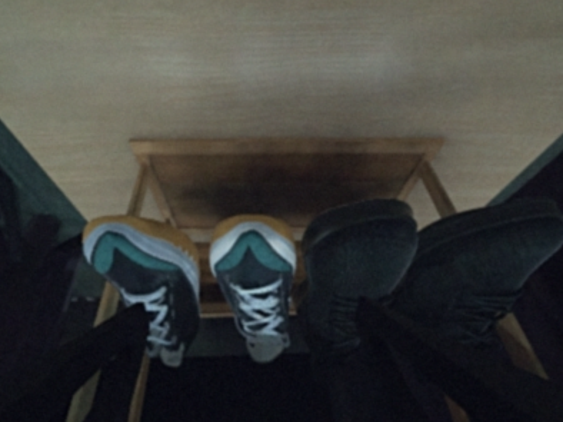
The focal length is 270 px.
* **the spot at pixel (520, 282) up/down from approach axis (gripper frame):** 3 in down
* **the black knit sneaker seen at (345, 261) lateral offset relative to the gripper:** 3 in right
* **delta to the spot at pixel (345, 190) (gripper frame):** 7 in right, 3 in down and 15 in forward
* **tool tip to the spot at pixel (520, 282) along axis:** 4 in
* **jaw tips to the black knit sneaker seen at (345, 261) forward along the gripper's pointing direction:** 4 in
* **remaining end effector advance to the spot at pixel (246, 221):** 4 in
